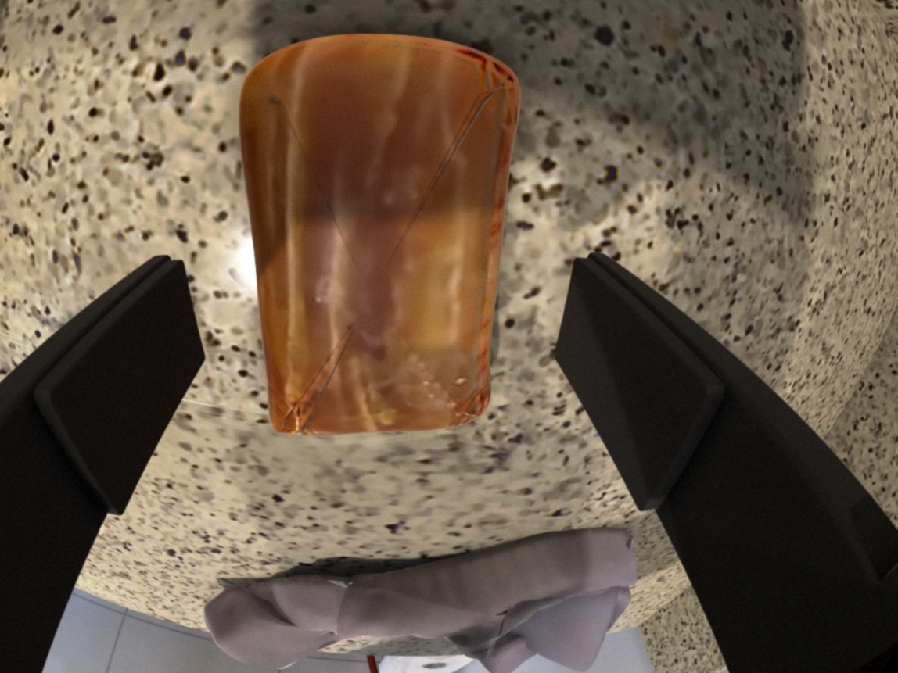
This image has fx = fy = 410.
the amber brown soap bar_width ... 5.7 centimeters.
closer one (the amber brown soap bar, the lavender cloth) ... The amber brown soap bar.
